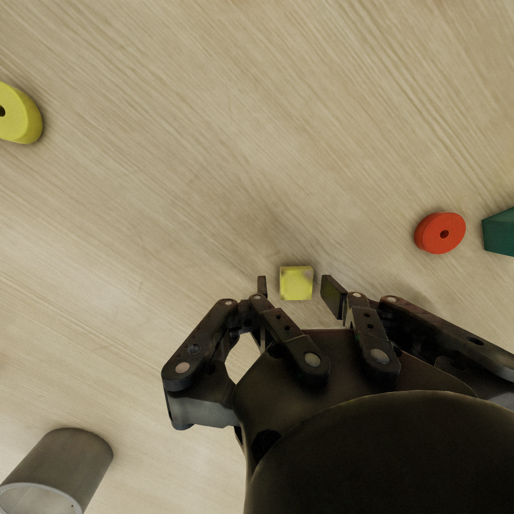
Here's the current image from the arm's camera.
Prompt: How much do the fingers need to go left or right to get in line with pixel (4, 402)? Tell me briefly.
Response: Approximately 13.3 inches to the left.

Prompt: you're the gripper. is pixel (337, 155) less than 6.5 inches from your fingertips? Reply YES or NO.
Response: YES

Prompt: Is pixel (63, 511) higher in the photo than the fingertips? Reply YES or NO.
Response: NO.

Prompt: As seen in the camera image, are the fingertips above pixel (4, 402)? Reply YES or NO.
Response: YES.

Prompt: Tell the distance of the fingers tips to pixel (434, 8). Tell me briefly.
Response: My estimate: 8.5 inches.

